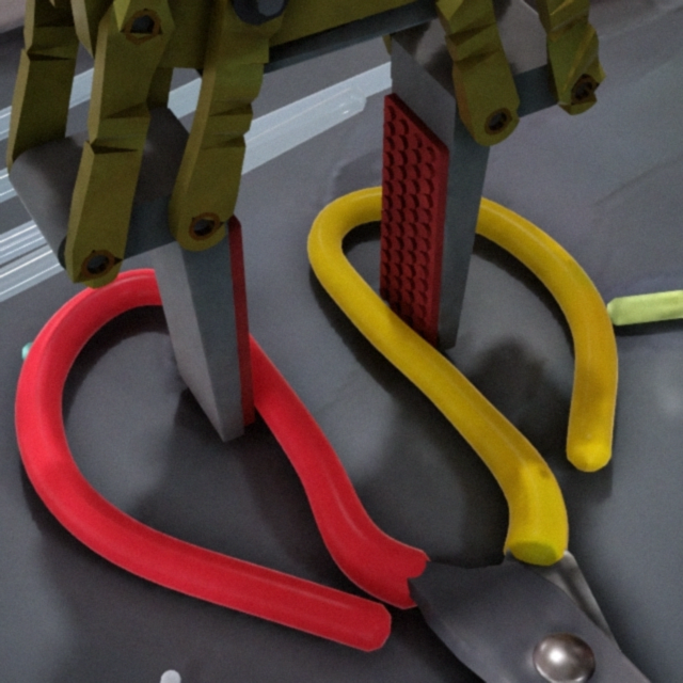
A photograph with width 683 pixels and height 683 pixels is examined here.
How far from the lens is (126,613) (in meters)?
0.270

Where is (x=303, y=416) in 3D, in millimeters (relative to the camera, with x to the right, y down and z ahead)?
(-8, 15, 286)

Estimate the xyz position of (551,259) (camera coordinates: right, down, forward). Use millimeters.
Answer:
(48, -19, 324)

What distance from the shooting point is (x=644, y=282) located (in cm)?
33.3

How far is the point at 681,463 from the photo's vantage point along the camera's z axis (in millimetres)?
295

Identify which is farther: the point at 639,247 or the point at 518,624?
the point at 639,247

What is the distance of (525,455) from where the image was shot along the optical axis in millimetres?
282

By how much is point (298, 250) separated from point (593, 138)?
0.088 m

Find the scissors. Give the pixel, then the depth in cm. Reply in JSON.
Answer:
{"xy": [545, 590], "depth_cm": 26.0}

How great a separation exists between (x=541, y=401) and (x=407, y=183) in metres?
0.058

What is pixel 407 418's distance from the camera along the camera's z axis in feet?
0.996

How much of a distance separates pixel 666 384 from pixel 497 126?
0.079 metres

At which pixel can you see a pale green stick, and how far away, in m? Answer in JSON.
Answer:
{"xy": [630, 314], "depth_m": 0.319}

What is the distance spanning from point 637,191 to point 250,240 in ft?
0.324

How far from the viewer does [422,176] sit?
0.923ft

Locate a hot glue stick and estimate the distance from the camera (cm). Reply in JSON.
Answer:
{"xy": [333, 111], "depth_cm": 36.5}

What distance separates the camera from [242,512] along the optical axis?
28.6cm

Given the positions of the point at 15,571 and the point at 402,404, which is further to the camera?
the point at 402,404

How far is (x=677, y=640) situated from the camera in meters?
0.265

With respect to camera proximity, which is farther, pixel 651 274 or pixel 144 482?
pixel 651 274
